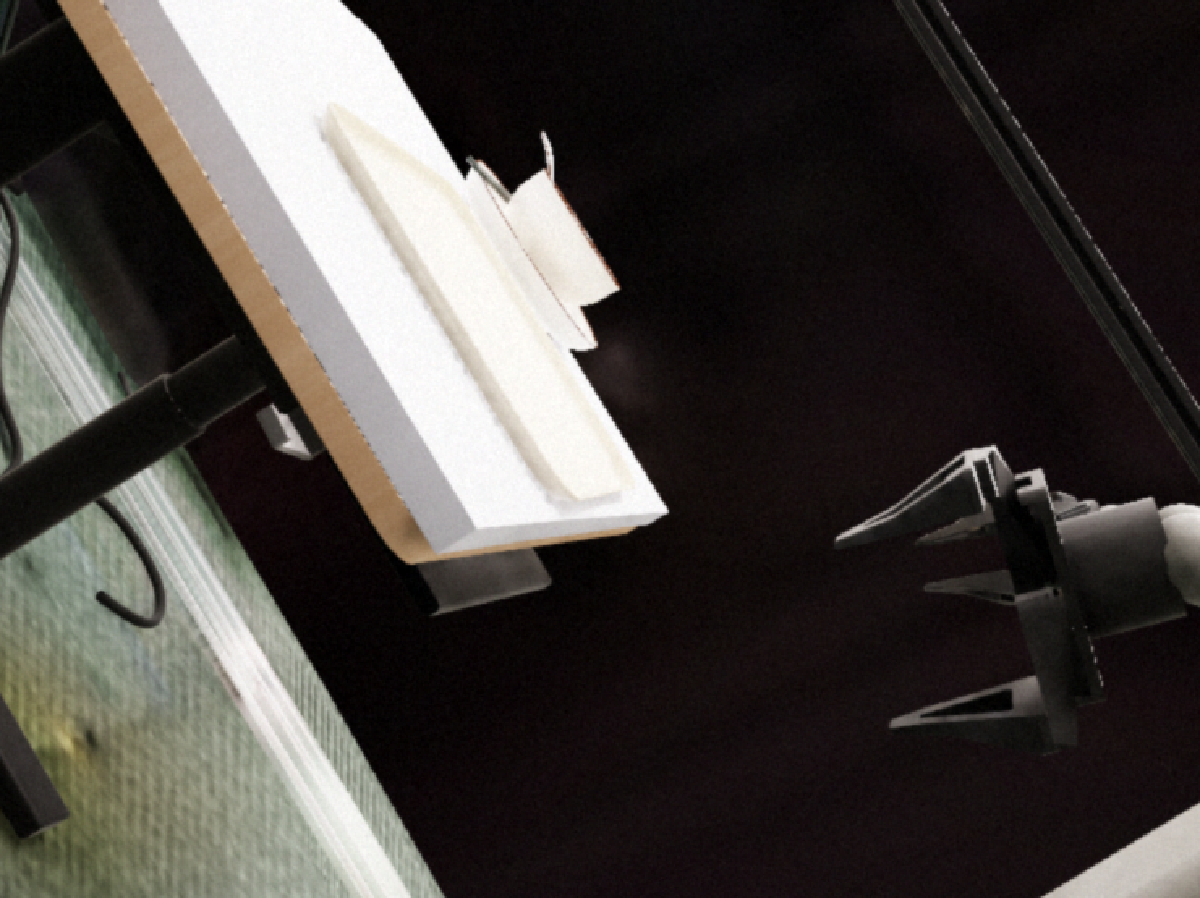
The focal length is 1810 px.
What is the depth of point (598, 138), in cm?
234.4
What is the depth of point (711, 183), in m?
2.34
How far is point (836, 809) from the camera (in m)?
2.33
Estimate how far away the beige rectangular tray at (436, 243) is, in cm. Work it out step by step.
Actual span ≈ 28.2 cm
Opposite edges: (365, 121), (596, 496)
Span in the image = sqrt((596 - 365)^2 + (496 - 121)^2) = 440 px
Depth = focal length * actual span / span in the image = 1810 * 28.2 / 440 = 116.0 cm
